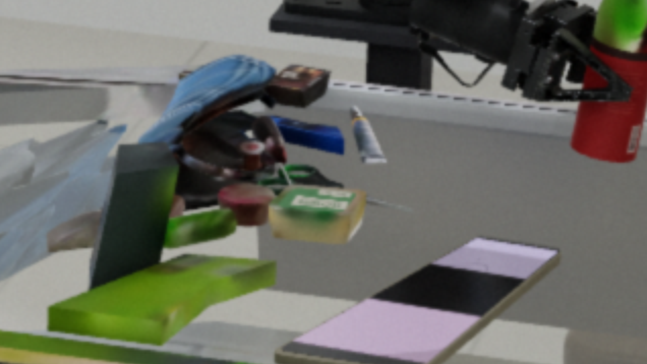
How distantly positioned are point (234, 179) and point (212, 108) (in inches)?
4.50

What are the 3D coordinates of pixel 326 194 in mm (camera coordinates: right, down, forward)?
(2, 10, 3384)

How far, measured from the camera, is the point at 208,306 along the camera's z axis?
10.596ft

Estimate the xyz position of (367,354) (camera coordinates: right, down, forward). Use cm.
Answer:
(3.2, 12.8, 313.4)

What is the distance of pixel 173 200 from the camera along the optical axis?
3377mm

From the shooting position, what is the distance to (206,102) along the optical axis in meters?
3.51

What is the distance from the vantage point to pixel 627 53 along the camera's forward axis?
11.493 feet

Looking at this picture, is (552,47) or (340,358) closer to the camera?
(340,358)

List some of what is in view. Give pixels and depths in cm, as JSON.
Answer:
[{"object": "small green bottle", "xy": [214, 218], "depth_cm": 334.2}, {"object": "tall dark box", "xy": [137, 247], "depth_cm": 324.0}, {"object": "green box", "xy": [145, 308], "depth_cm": 317.3}]

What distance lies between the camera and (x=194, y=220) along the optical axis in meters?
3.33

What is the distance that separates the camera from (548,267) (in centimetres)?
331.2

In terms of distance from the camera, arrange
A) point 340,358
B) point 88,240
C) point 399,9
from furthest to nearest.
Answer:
point 399,9, point 88,240, point 340,358

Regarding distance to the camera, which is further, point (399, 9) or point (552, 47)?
point (399, 9)

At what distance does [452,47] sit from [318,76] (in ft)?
0.62

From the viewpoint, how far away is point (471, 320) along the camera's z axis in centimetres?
320.1

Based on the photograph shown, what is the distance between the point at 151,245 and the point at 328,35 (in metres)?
0.62

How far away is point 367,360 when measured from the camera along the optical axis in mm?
3124

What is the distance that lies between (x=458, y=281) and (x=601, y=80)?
32.0 cm
